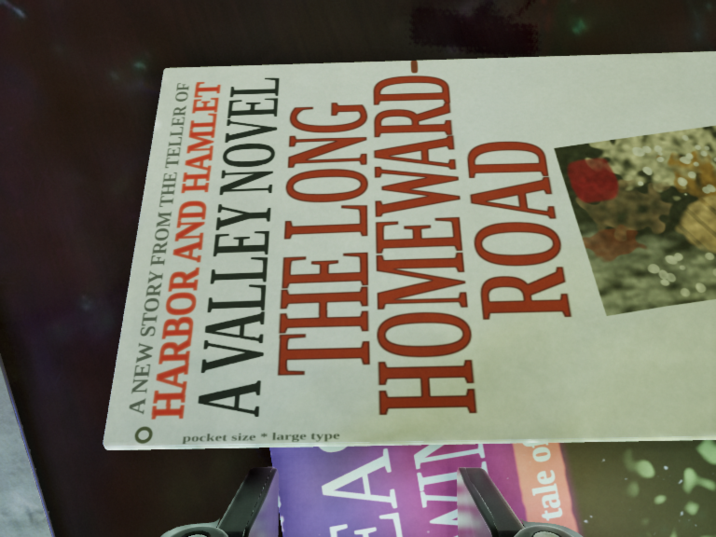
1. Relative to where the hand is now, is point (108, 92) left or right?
left
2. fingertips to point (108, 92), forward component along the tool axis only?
36 millimeters
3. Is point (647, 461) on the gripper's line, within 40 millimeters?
no
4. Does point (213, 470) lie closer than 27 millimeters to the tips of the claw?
no
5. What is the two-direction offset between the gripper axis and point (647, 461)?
right by 78 millimeters and up by 11 millimeters
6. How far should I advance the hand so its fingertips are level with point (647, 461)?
5 millimeters
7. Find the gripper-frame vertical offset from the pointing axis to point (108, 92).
up by 128 millimeters
